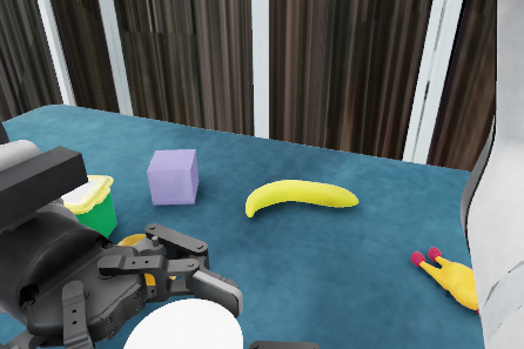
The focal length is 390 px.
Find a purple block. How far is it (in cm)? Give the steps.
Pixel: (175, 181)
Endpoints: (171, 150), (173, 204)
Apparent size = sqrt((173 - 171)^2 + (204 - 150)^2) = 54 px
Actual size ≈ 9.3 cm
Distance from the camera = focal length * actual size / apparent size = 390 * 9.3 / 54 = 67.2 cm
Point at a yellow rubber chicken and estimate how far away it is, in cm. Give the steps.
Pixel: (450, 279)
Endpoints: (443, 287), (462, 264)
Apparent size = sqrt((462 - 443)^2 + (287 - 264)^2) = 30 px
Actual size ≈ 3.8 cm
Distance from the camera = focal length * actual size / apparent size = 390 * 3.8 / 30 = 49.4 cm
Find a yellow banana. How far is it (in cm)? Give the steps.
Pixel: (280, 195)
Endpoints: (247, 200), (346, 190)
Apparent size = sqrt((346 - 247)^2 + (200 - 190)^2) = 100 px
Actual size ≈ 16.2 cm
Distance from the camera = focal length * actual size / apparent size = 390 * 16.2 / 100 = 63.2 cm
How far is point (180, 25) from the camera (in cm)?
130.1
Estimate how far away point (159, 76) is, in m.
1.449
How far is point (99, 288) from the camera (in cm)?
25.9
